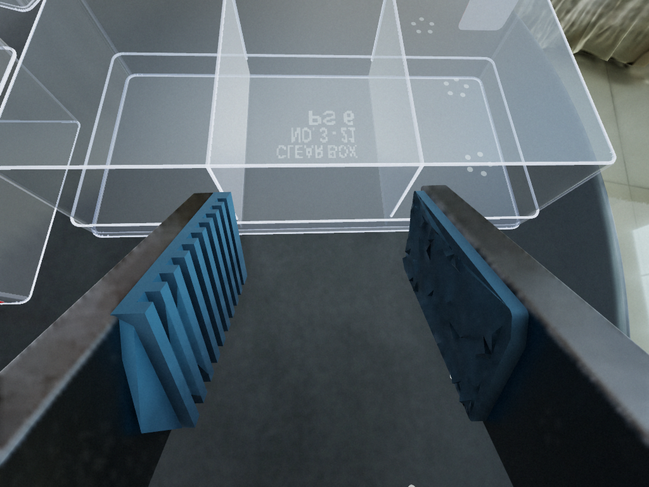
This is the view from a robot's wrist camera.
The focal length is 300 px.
Query: Please report the distance between the lens and the spot at (412,406). [cm] No need to be exact. Leave out the unit.
Result: 12
Query: How far does the camera sit from the spot at (124,467) in cm? No need to be exact. Leave out the unit.
Result: 4
Query: I'm wondering how far the spot at (591,236) is from the spot at (436,186). [cm] No need to be exact. Leave out the unit.
Result: 14
Query: Estimate how far the spot at (426,337) lies from the spot at (412,406) in the physical scene. [cm] No need to be exact. Leave out the unit.
Result: 3
Query: closest to cam between the spot at (436,186) and the spot at (426,337)?
Result: spot at (436,186)
Query: what is distance of the spot at (548,238) to the camera
[cm] No need to be exact. Leave out the unit.
Result: 15
Query: What depth would a depth sensor at the camera report for the spot at (174,376) in cm? No need to be exact. Leave out the unit.
Result: 4
Query: what is distance of the spot at (591,236) to the camera
[cm] No need to be exact. Leave out the unit.
Result: 15
